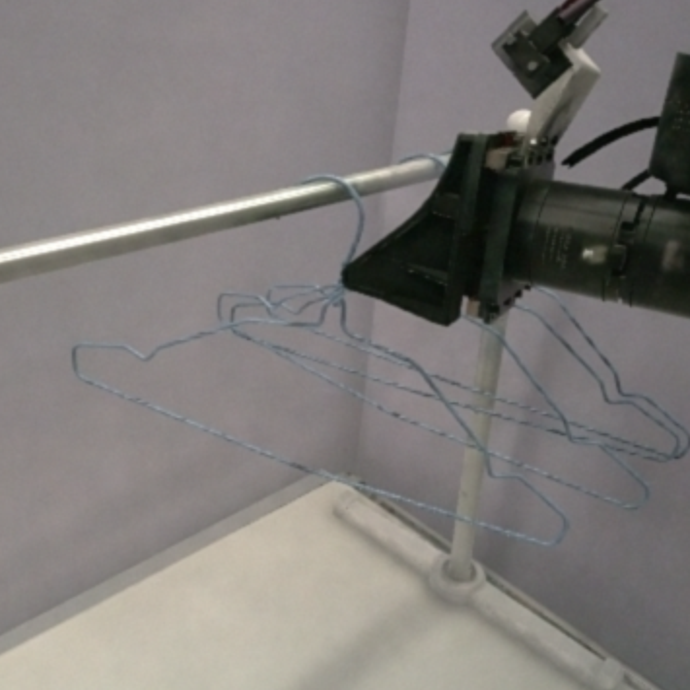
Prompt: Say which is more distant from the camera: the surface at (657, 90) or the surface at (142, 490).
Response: the surface at (142, 490)

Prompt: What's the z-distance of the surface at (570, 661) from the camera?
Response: 72.4 cm

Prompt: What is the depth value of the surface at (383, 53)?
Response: 78.8 cm

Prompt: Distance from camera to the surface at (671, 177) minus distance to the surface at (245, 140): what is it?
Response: -38.5 cm

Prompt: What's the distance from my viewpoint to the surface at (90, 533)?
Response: 76.0 cm

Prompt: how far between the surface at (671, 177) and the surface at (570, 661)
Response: 57.0 cm

